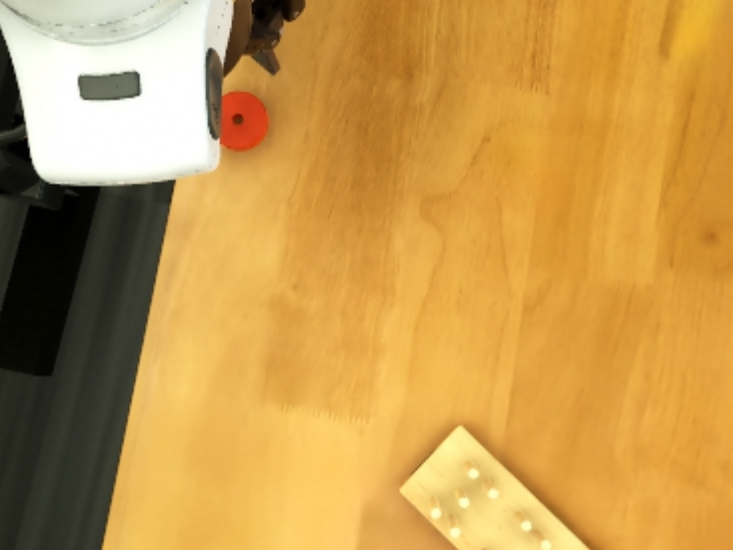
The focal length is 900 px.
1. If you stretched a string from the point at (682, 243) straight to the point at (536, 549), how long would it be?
20 centimetres
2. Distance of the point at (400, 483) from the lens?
53 centimetres
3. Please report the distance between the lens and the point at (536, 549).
51 centimetres
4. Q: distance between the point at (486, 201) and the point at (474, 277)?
5 centimetres
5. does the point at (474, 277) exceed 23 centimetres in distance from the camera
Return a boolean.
true
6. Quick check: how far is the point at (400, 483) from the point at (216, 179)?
22 centimetres
